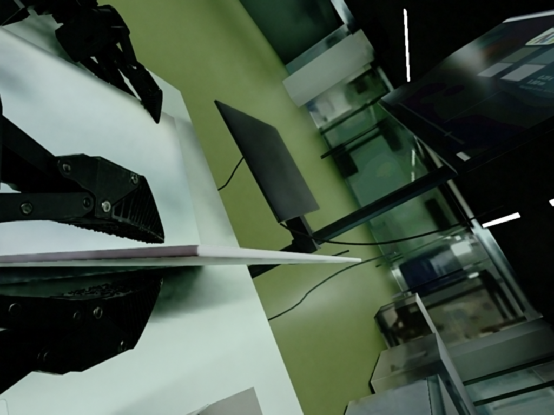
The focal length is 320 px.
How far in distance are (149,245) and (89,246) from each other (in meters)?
0.09

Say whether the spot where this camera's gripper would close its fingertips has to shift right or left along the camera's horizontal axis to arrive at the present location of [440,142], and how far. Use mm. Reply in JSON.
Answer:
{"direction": "right", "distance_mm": 325}

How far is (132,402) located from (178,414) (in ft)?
0.21

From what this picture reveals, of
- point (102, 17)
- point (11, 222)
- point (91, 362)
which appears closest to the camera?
point (91, 362)

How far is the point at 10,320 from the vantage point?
0.287ft

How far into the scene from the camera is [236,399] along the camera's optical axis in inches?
8.13

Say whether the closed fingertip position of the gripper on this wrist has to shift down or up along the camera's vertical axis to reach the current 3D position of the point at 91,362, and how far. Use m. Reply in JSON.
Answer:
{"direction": "down", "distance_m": 0.026}

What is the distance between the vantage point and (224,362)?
0.48 meters

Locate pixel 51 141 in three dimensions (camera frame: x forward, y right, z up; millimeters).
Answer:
(355, -248, 72)

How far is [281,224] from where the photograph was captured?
2.109 ft

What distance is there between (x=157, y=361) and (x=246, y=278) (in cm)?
28.9

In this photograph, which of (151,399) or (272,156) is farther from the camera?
(272,156)

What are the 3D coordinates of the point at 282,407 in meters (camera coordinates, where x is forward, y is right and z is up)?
(0.553, 0.010, -0.341)

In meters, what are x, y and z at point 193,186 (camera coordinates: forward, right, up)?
(0.649, -0.168, 0.043)

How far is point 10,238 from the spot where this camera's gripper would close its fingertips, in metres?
0.19

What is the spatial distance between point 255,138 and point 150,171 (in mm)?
335

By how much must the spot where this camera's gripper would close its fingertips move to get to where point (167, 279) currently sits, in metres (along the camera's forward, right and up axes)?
(0.264, -0.080, -0.071)

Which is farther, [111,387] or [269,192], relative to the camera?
[269,192]

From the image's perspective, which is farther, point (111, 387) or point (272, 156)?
point (272, 156)

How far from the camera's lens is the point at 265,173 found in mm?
707

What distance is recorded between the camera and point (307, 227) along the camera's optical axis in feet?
2.63

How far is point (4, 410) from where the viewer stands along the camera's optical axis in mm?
243

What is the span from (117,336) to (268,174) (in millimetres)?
601

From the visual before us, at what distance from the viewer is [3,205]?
0.09m

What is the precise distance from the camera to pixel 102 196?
128mm

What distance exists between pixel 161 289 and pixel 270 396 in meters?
0.27

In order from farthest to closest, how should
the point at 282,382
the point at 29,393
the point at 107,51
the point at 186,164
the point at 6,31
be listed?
the point at 186,164, the point at 282,382, the point at 107,51, the point at 6,31, the point at 29,393
